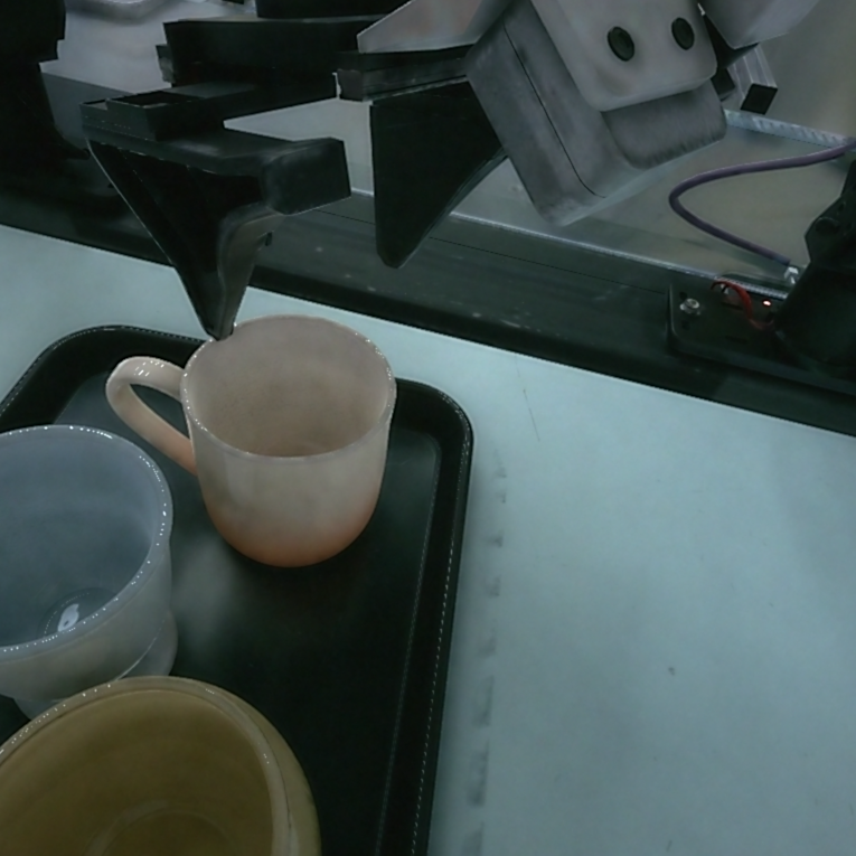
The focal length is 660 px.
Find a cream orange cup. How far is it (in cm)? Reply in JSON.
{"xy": [289, 449], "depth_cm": 35.0}
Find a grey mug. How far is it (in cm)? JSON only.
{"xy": [81, 516], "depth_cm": 26.4}
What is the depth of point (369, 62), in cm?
15.0
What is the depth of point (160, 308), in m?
0.43
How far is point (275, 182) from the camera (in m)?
0.14
